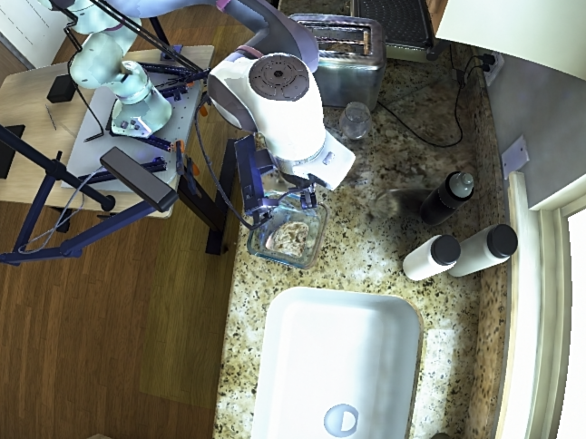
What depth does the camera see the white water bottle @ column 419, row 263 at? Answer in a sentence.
Relative to the camera, the white water bottle @ column 419, row 263 sits at a depth of 26.5 inches.
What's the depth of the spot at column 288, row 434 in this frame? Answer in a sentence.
The photo places the spot at column 288, row 434 at a depth of 35.6 inches.
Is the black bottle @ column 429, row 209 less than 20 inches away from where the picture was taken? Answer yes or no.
no
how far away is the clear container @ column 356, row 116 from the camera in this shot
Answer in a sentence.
The clear container @ column 356, row 116 sits 35.7 inches from the camera.
